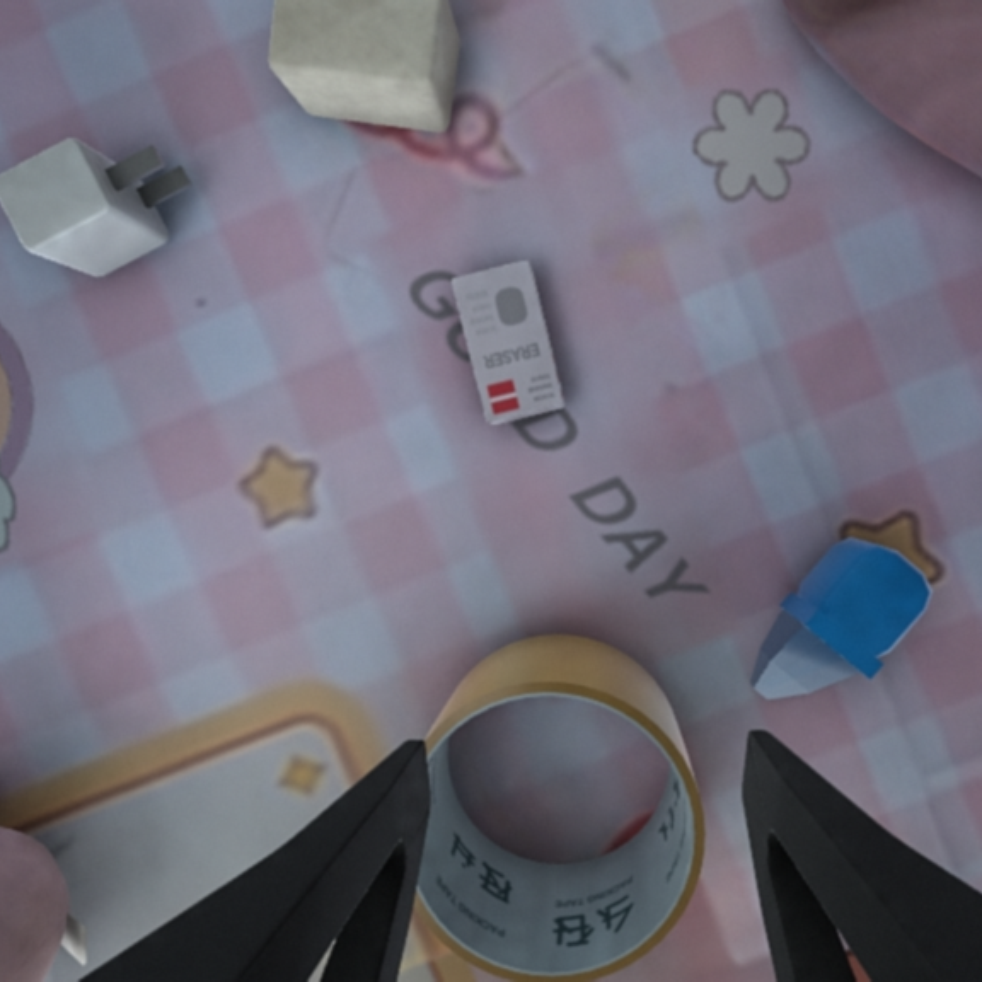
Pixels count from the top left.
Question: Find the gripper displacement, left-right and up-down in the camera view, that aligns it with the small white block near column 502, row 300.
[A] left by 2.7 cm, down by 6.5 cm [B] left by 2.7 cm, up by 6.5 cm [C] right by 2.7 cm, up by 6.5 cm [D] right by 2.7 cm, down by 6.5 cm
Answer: [B] left by 2.7 cm, up by 6.5 cm

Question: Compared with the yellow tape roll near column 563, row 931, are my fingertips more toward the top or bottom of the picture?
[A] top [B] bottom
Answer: [A] top

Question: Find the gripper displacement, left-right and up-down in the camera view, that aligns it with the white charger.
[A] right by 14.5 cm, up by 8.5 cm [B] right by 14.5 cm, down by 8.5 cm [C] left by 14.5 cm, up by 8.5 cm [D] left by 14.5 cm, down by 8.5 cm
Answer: [C] left by 14.5 cm, up by 8.5 cm

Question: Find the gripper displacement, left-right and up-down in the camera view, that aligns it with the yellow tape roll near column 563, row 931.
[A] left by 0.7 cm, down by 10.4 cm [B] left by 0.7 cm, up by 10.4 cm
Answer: [A] left by 0.7 cm, down by 10.4 cm

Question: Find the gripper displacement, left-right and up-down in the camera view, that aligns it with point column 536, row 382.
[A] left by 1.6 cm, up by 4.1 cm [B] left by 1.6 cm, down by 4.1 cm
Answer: [A] left by 1.6 cm, up by 4.1 cm

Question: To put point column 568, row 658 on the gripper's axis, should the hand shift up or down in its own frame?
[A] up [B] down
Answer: [B] down

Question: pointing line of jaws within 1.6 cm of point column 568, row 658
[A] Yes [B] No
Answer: [B] No

